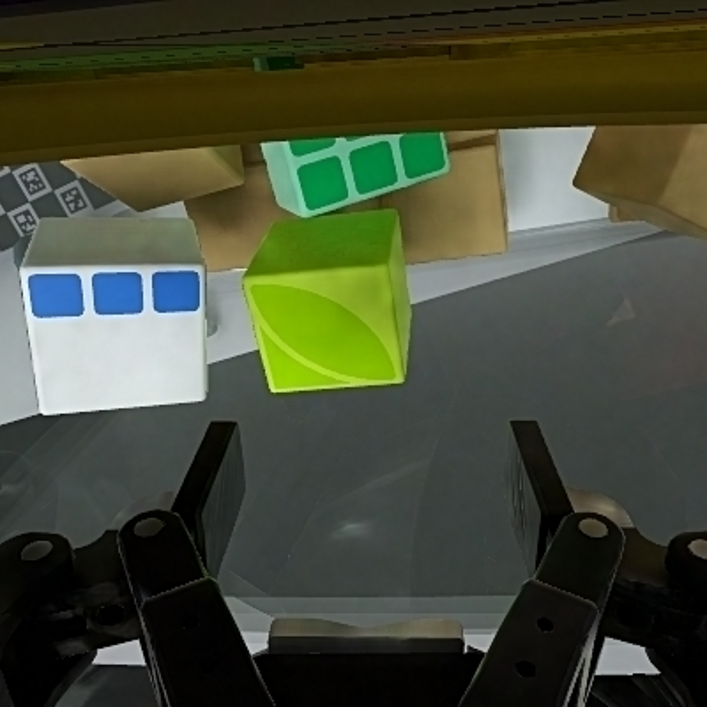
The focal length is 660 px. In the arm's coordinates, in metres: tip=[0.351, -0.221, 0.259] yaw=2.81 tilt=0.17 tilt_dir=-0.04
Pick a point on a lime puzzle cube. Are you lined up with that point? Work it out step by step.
Lime puzzle cube: pixel (352, 288)
Spot straight below the gripper: (437, 232)
Offset right in the image ≈ -0.022 m
Offset up in the image ≈ 0.009 m, ignoring height (the point only appears below the landing spot because of the viewpoint)
Image right, in the arm's axes = (cos(yaw), sin(yaw)) = (cos(2.81), sin(2.81)) = (-0.946, 0.326)
Image up, in the arm's axes = (-sin(yaw), cos(yaw)) = (-0.326, -0.946)
Move = offset right × image right + offset up × image up = -0.022 × (-0.946, 0.326) + 0.009 × (-0.326, -0.946) = (0.018, -0.016) m
Target = tip + move = (0.351, -0.221) + (0.018, -0.016) = (0.369, -0.237) m
Distance to move = √(0.018² + (-0.016)²) = 0.024 m
Lined up (within 0.02 m)? 0.024 ≥ 0.02, so no
